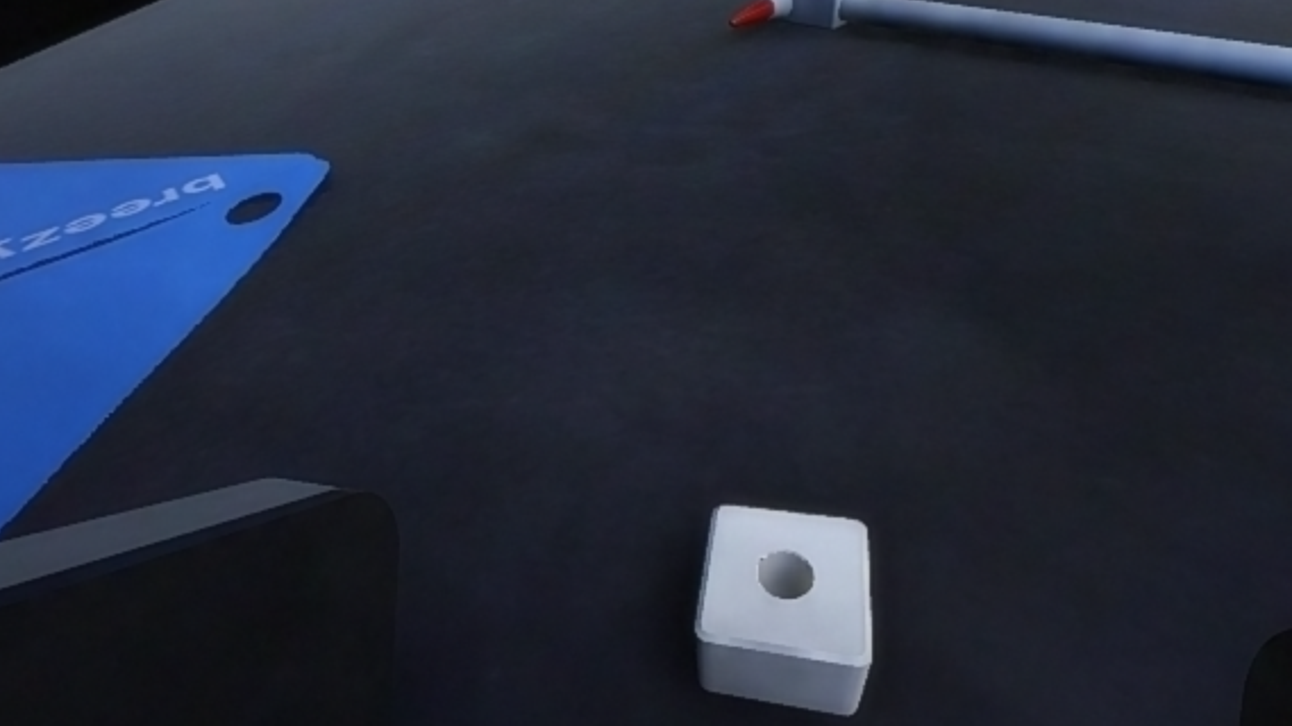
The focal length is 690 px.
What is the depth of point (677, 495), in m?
0.095
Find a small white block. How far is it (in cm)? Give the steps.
Location: (786, 611)
Endpoints: (773, 703), (803, 513)
Span in pixels = √((803 - 773)² + (703 - 513)²) = 192 px
Physical span ≈ 2.0 cm
Depth = focal length · physical span / span in pixels = 690 · 2.0 / 192 = 7.2 cm
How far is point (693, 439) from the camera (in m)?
0.102
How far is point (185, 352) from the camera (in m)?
0.132
